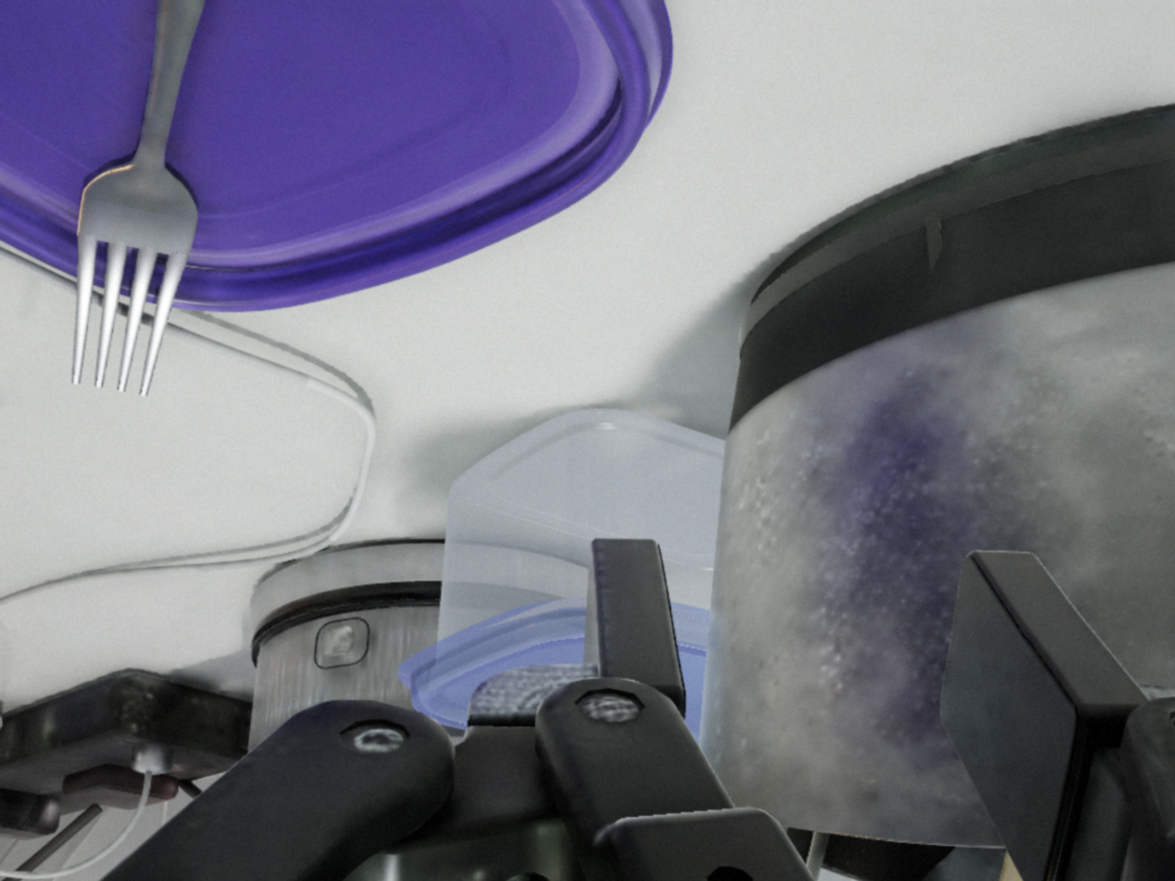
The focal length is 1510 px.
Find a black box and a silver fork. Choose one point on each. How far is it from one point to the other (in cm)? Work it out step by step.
Black box: pixel (53, 750), depth ≈ 73.5 cm
Silver fork: pixel (144, 205), depth ≈ 35.1 cm
Offset across the image ≈ 22.1 cm
Depth offset = 73.5 - 35.1 = 38.4 cm
Distance = sqrt(offset across the image^2 + depth offset^2) = sqrt(22.1^2 + 38.4^2) = 44.3 cm
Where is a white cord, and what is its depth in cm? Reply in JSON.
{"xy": [250, 357], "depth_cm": 41.0}
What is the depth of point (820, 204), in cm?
35.8
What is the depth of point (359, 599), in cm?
55.4
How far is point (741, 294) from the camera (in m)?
0.396
